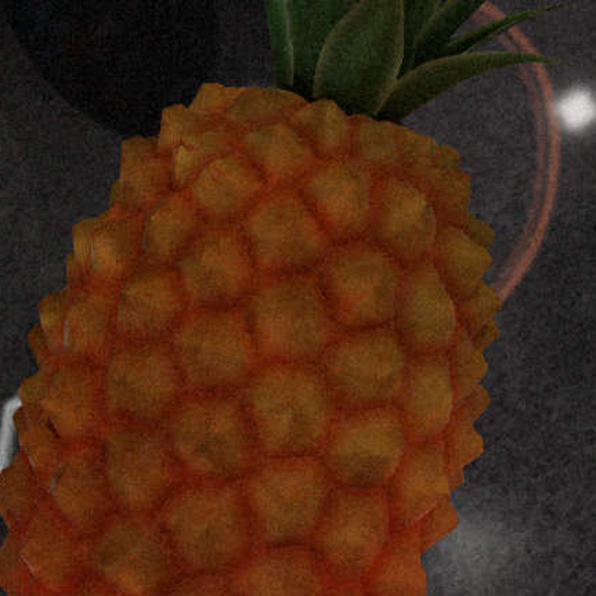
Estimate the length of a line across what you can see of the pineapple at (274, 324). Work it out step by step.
True span ≈ 8.8 cm
Endpoints: (66, 277), (485, 373)
Span in the image = √((485 − 66)² + (373 − 277)²) = 430 px
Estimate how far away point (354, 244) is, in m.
0.22
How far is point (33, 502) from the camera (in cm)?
23.8
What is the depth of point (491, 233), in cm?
24.7
